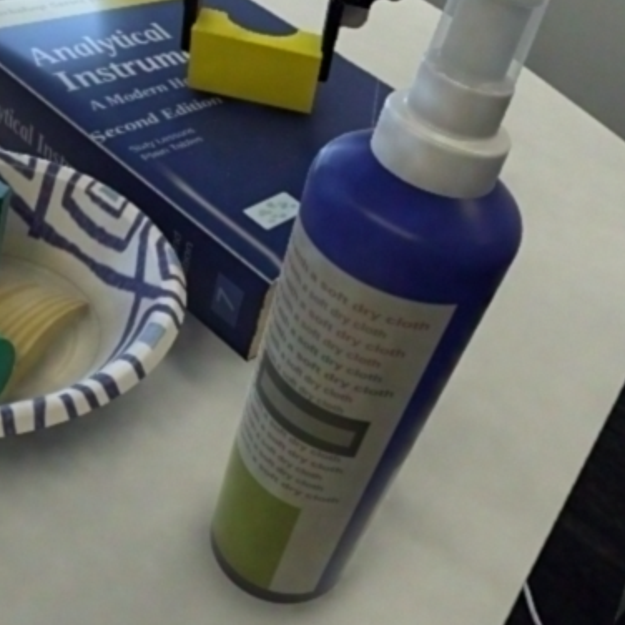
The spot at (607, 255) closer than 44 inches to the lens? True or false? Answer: True
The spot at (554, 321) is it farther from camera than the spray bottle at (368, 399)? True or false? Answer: True
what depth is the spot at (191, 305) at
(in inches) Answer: 12.6 inches
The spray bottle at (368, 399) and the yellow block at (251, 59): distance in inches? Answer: 9.5 inches
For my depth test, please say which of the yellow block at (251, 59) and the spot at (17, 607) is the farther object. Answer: The yellow block at (251, 59)
